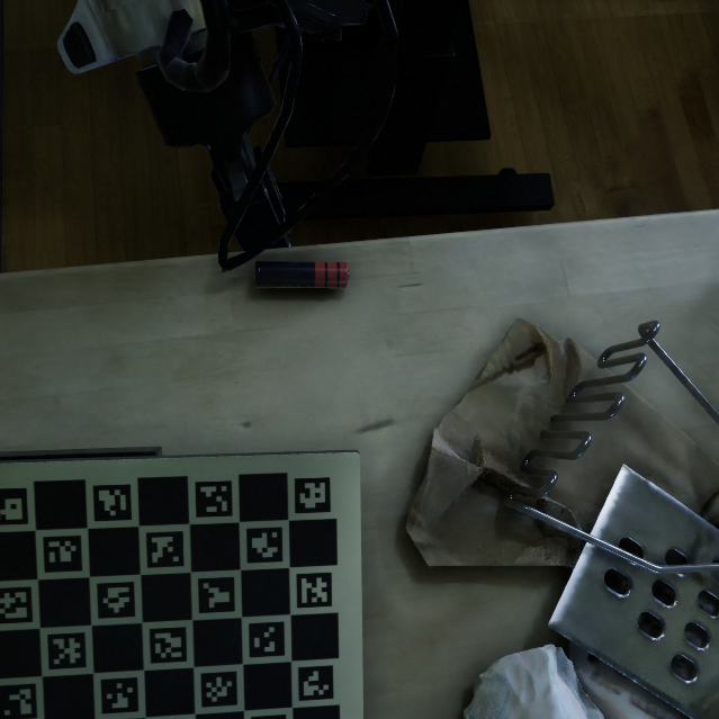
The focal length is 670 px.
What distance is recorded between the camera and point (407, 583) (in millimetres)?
332

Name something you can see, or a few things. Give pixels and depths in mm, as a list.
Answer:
- battery [288,278]: 353 mm
- black handled potato masher [695,394]: 330 mm

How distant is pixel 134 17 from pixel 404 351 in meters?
0.23

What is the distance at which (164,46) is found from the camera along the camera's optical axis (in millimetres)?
331

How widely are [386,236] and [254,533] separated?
1.16 meters

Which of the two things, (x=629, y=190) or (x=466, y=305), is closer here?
(x=466, y=305)

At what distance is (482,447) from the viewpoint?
0.34 meters

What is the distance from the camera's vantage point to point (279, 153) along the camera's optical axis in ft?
4.63

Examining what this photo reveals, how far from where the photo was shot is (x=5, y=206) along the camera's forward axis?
133.1cm

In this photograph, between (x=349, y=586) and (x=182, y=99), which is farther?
(x=182, y=99)

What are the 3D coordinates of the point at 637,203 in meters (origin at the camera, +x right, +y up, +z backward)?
(0.606, 0.341, -1.456)

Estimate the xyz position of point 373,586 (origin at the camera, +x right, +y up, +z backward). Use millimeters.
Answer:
(7, -112, -330)

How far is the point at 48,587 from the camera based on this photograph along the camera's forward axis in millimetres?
268

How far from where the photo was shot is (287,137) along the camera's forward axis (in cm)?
125.3

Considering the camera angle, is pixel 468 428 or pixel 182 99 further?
pixel 182 99

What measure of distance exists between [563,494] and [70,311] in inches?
10.78

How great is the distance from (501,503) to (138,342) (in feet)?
0.67

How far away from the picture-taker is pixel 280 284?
354mm
